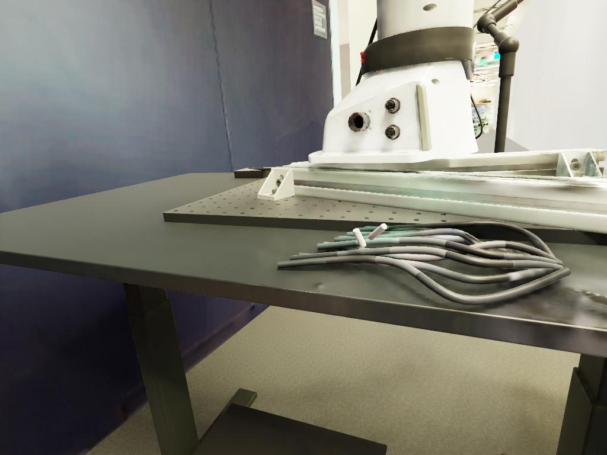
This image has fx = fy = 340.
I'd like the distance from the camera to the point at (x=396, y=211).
37.7 cm
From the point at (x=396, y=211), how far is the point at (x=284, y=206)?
14.3 cm
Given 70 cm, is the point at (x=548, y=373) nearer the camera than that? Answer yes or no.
no
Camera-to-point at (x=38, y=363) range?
88.9 cm
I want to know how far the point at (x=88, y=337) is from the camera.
99.4 cm
